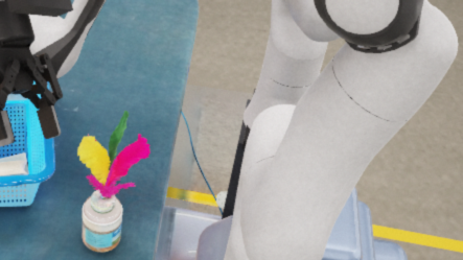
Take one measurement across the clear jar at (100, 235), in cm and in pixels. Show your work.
Actual size: about 6.5 cm
Opposite edges: (82, 236), (121, 235)
Size in the image = sqrt((121 - 82)^2 + (236 - 235)^2) = 39 px
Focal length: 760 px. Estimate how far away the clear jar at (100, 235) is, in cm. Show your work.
Distance from the camera = focal length * actual size / size in the image = 760 * 6.5 / 39 = 126.7 cm
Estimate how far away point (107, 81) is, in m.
1.61
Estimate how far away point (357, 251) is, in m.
1.33
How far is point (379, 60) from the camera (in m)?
0.78
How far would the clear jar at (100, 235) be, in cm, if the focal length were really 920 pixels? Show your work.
Distance from the camera = focal length * actual size / size in the image = 920 * 6.5 / 39 = 153.3 cm
